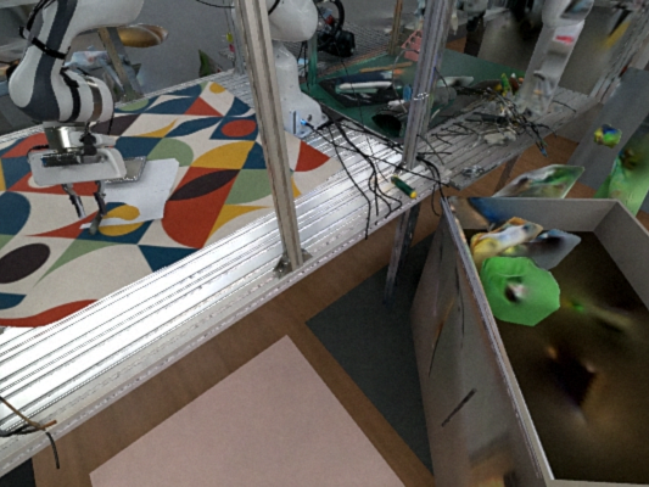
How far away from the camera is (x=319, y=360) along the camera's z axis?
1.352m

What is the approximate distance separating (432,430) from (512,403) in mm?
604

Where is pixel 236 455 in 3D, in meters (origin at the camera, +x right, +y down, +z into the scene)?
(-0.302, 0.732, 1.128)

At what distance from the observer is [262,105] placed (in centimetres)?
46.9

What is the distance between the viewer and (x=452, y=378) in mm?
919

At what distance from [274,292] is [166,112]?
3.180 ft

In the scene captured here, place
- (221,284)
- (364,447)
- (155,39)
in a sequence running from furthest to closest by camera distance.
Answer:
(155,39), (364,447), (221,284)

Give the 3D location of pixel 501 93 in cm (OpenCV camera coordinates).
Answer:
(76.2, -64.8, 140.7)

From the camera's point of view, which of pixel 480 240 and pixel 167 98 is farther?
pixel 167 98

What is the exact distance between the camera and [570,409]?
0.695m

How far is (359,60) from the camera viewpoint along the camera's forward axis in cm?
174.1

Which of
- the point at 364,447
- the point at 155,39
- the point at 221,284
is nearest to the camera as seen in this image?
the point at 221,284

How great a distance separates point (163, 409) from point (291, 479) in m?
0.546

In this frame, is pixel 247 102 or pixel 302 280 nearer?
pixel 247 102

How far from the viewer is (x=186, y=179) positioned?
981 millimetres

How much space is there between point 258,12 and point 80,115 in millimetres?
525

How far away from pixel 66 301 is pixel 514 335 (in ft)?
3.381

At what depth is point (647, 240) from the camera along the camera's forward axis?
0.859m

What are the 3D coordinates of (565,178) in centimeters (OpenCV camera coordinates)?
(86.5, -23.3, 116.8)

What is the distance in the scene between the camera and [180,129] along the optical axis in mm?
1188

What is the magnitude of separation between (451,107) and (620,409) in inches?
43.73

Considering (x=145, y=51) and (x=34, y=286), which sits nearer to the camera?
(x=34, y=286)

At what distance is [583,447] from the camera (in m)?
0.648
